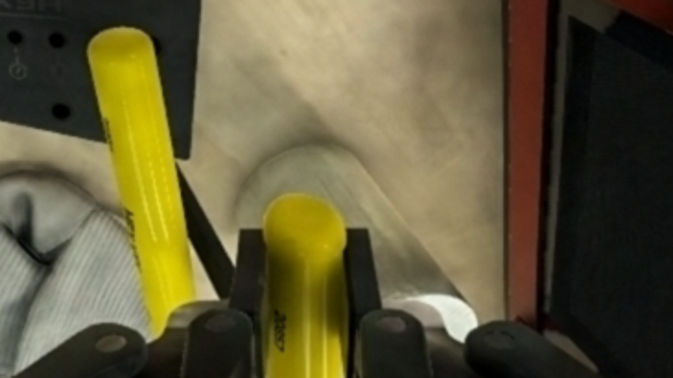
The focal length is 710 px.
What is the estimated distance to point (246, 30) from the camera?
16.10 inches

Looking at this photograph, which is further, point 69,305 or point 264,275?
point 69,305

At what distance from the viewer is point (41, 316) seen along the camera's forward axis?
0.42m

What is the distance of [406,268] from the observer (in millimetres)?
379

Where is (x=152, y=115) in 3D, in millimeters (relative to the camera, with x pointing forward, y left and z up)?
(204, 54, 21)

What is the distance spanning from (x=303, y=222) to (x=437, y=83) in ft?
1.15

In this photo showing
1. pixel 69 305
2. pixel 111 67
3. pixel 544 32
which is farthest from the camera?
pixel 69 305

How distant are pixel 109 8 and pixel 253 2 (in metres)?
0.10

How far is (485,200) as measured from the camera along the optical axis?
1.898ft

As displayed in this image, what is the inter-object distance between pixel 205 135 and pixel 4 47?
5.41 inches

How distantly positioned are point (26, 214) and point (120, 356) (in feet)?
1.05

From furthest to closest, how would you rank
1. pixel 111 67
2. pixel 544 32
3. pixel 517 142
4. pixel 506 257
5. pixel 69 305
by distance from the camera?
pixel 506 257
pixel 517 142
pixel 69 305
pixel 544 32
pixel 111 67

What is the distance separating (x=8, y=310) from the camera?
426mm

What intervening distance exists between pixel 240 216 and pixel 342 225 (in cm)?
31.2

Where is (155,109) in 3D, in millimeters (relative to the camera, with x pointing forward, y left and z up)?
(205, 53, 23)

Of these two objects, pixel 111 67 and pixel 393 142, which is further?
pixel 393 142

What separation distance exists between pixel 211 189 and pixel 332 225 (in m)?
0.32

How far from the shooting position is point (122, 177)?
0.695ft

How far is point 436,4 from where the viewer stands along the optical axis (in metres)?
0.45

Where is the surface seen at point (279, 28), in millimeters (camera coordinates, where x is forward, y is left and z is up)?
(417, 34, 94)

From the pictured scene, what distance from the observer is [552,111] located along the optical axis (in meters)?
0.43

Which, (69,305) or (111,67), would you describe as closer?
(111,67)

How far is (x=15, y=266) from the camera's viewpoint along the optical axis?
1.327ft
